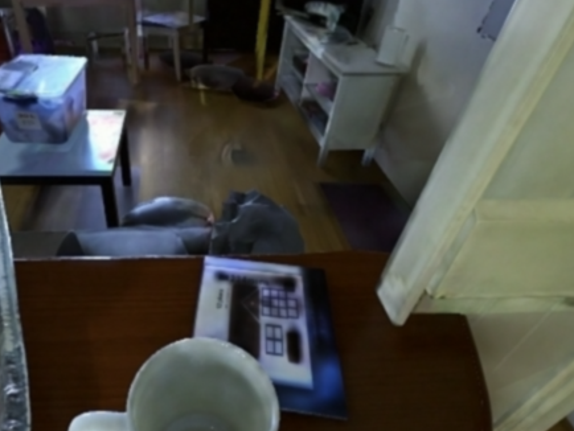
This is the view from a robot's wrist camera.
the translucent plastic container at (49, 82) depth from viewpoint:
155.8 cm.
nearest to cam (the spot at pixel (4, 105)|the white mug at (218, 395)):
The white mug at (218, 395).
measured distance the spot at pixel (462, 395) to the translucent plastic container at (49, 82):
180.6 cm.
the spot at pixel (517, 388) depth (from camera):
58.6 cm.
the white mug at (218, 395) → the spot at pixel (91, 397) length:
10.7 cm.
